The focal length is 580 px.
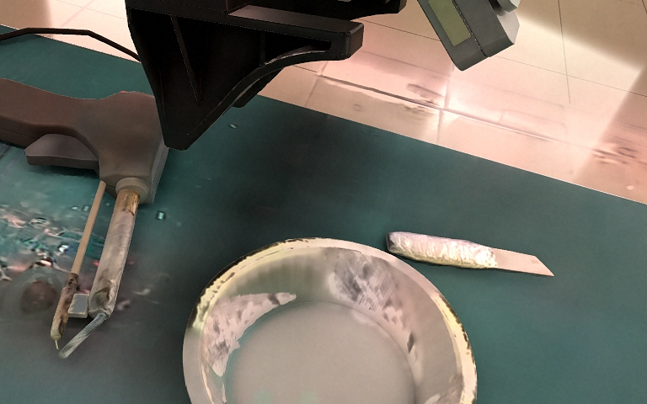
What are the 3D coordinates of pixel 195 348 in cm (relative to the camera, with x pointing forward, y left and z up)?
(25.8, 5.7, -6.6)

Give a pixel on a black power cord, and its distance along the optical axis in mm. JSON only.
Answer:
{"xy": [102, 38], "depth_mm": 500}

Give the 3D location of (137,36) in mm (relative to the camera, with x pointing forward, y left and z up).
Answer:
(251, 81, 72)

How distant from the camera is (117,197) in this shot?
34.2 centimetres

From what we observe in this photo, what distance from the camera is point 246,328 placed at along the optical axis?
31.0 centimetres

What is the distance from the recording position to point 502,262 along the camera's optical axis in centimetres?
37.3

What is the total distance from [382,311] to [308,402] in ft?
0.215

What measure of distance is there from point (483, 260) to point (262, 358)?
155 mm

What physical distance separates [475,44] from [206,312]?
0.550 feet

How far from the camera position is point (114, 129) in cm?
36.6

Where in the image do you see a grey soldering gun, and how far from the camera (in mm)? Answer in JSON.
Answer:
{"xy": [129, 166], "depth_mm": 345}

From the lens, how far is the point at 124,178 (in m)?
0.343

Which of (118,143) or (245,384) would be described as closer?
(245,384)

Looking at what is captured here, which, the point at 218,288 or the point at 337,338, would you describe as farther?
the point at 337,338

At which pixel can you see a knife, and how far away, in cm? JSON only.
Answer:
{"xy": [440, 255], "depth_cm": 36.3}

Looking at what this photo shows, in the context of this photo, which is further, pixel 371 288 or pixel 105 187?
pixel 105 187

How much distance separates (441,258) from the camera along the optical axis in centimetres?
36.2

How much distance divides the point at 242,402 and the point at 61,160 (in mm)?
188

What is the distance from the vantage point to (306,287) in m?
0.325

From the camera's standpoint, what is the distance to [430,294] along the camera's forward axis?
304 mm
